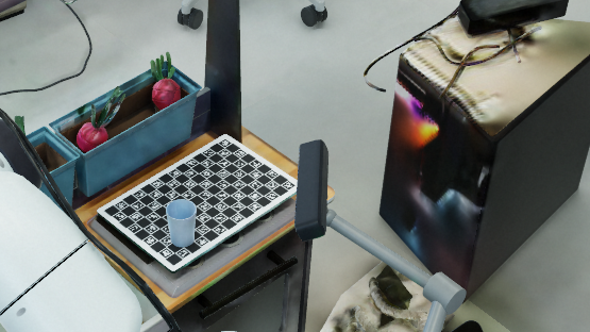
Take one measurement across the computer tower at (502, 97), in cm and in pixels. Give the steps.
Real size: about 62.7 cm
Endpoints: (382, 218), (578, 21)
Size in pixels = sqrt((578 - 382)^2 + (218 - 21)^2) = 278 px
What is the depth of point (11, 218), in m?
1.05
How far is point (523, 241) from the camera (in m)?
2.75
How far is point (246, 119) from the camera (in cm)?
313.2
